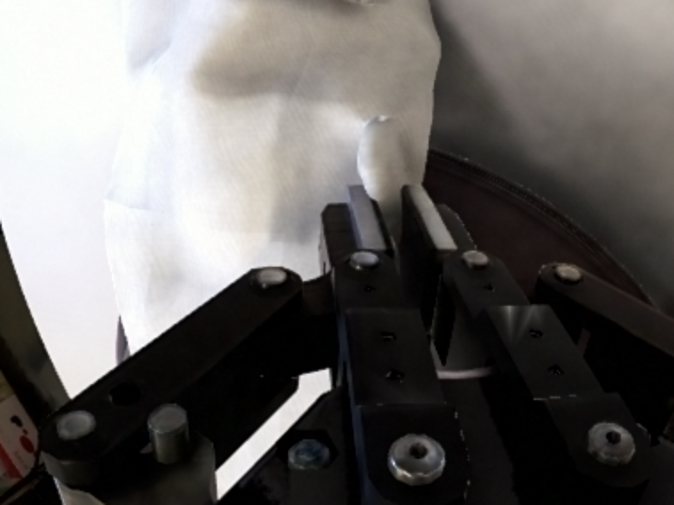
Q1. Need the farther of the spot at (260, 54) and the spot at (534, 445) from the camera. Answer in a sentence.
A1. My answer is the spot at (260, 54).

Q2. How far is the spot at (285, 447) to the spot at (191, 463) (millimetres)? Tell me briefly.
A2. Around 14 mm, point to point.

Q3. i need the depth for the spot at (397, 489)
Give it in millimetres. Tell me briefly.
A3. Approximately 71 mm.

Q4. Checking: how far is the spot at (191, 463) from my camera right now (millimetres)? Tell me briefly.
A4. Depth: 89 mm.

